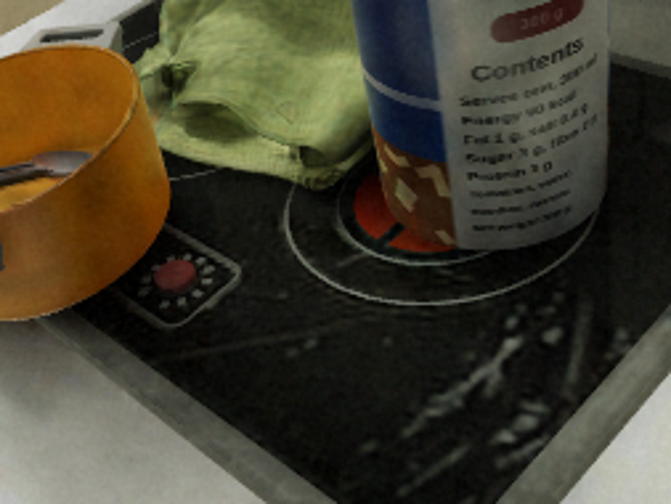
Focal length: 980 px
Input: How long would a straight line from the point at (319, 197) to the blue can at (478, 179) be?
A. 0.124 m
B. 0.062 m
C. 0.031 m
Output: B.
Input: the point at (367, 120) vs the point at (446, 126), which is further away
A. the point at (367, 120)
B. the point at (446, 126)
Output: A.
Input: Compared with the point at (343, 128), is the point at (547, 88) closer to the camera?
A. No
B. Yes
Output: B.
Input: Where along the depth axis is the blue can at (478, 179), counting from the camera?
A. 0.252 m
B. 0.548 m
Output: A.
Input: How far does the point at (319, 197) lie from the point of view of this shot?
A. 0.646 m
B. 0.299 m
C. 0.203 m
D. 0.440 m
Output: B.
